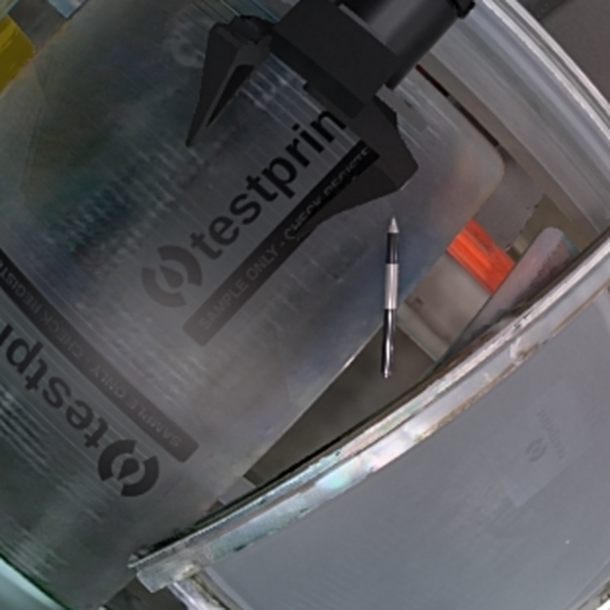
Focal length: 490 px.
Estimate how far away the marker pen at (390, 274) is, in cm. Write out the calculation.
Actual size ≈ 13.8 cm
Edge pixels: (386, 376), (393, 217)
Size in the image = sqrt((393 - 386)^2 + (376 - 217)^2) = 159 px
Depth = focal length * actual size / size in the image = 490 * 13.8 / 159 = 42.5 cm
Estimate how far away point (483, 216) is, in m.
0.982
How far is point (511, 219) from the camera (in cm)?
98.8
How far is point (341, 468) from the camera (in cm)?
38.6
